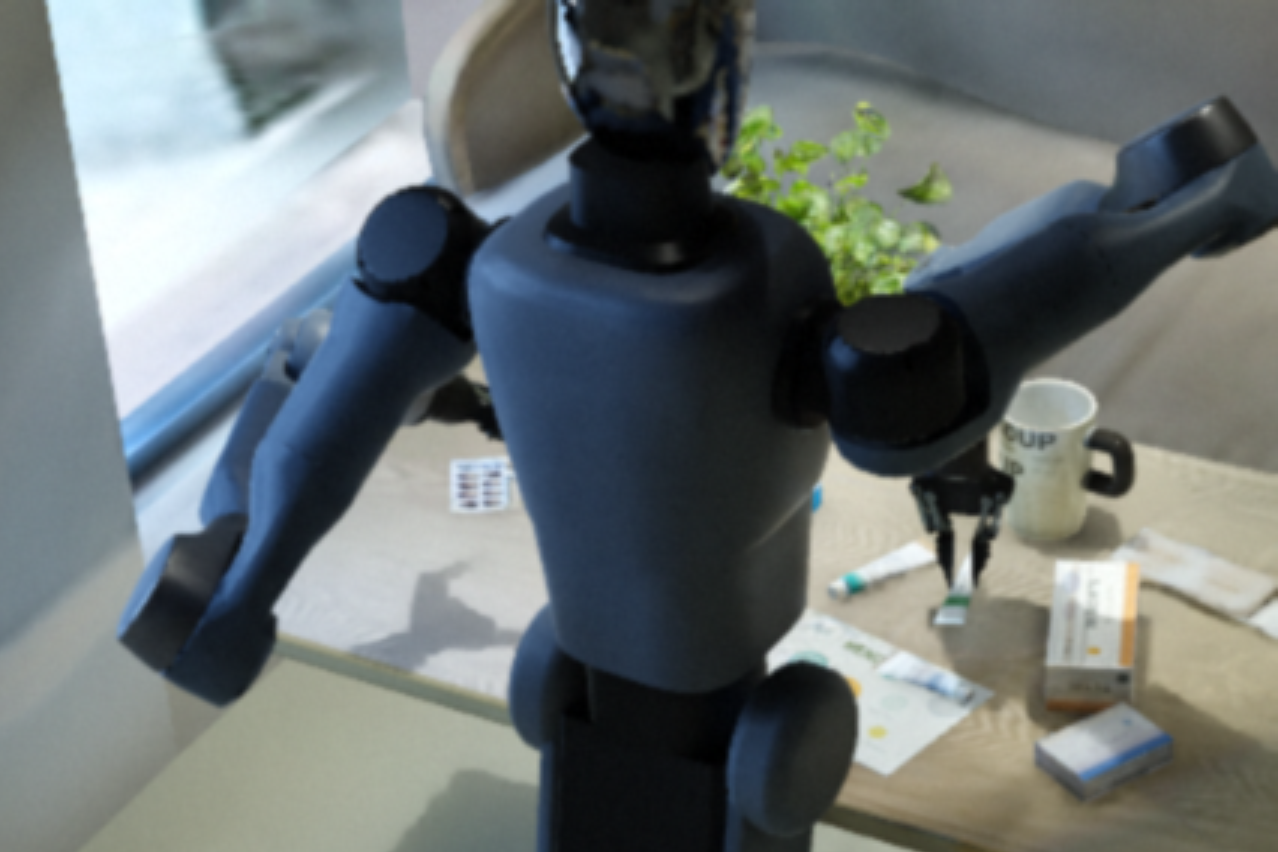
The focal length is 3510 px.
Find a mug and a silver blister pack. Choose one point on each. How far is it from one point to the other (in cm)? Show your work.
Mug: pixel (1036, 427), depth ~ 333.4 cm
Silver blister pack: pixel (475, 487), depth ~ 346.6 cm
Offset across the image ~ 53.8 cm
Depth offset = 346.6 - 333.4 = 13.2 cm
Total distance = sqrt(offset across the image**2 + depth offset**2) = sqrt(53.8**2 + 13.2**2) = 55.4 cm
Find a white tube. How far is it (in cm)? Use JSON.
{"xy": [922, 673], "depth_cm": 313.8}
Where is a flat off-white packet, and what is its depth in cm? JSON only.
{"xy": [1171, 556], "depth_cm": 326.5}
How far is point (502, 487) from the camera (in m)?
3.464
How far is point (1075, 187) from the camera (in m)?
2.870
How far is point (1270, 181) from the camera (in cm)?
271.5
